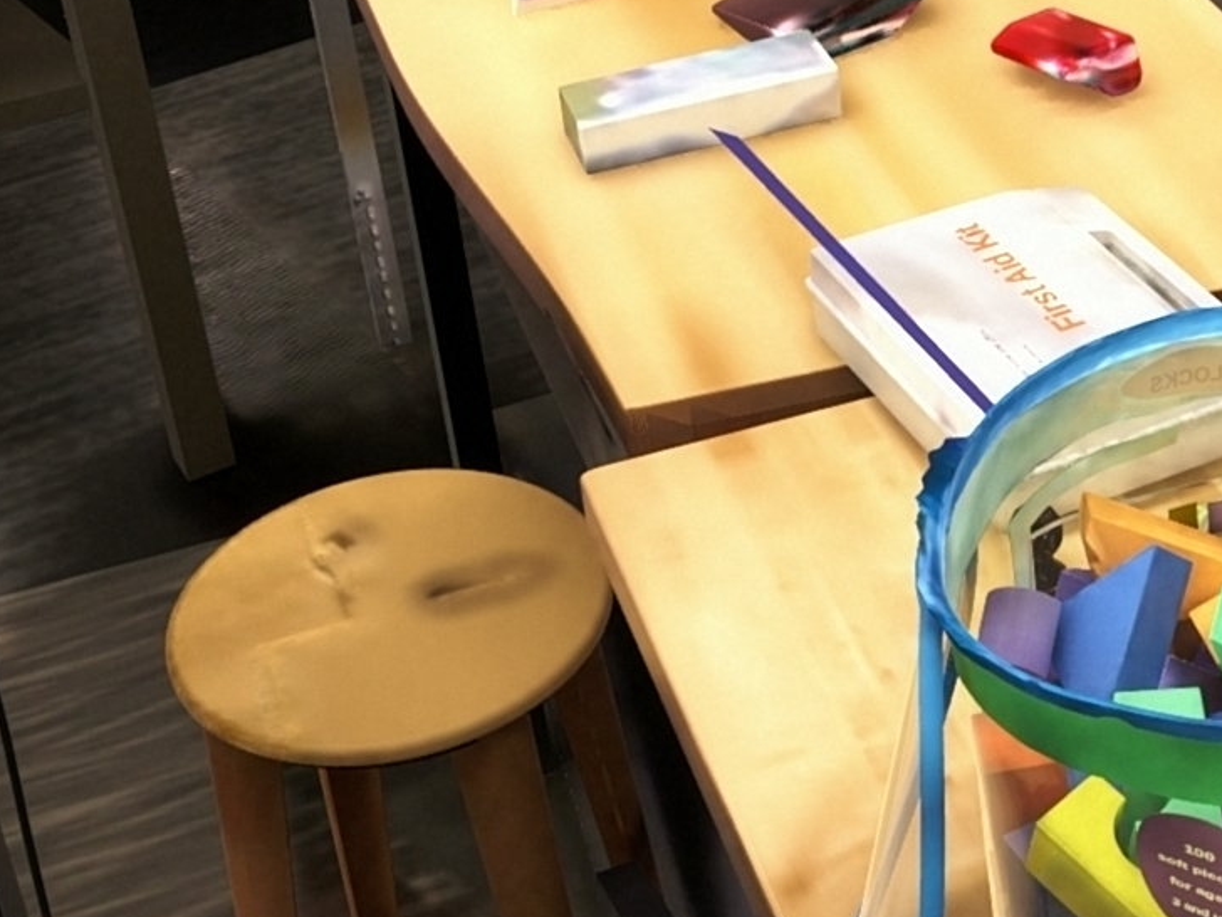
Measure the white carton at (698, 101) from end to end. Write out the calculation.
Real span ~ 20.0 cm
Edges: (565, 132), (837, 70)
Apparent span = sqrt((837 - 565)**2 + (132 - 70)**2) = 279 px
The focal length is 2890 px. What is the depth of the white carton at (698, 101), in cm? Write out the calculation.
Depth = focal length * real span / apparent span = 2890 * 20.0 / 279 = 207.2 cm
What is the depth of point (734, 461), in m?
1.73
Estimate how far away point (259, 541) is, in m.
2.26
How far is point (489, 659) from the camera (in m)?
2.10
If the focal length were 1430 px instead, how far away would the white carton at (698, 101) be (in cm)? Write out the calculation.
Depth = focal length * real span / apparent span = 1430 * 20.0 / 279 = 102.5 cm
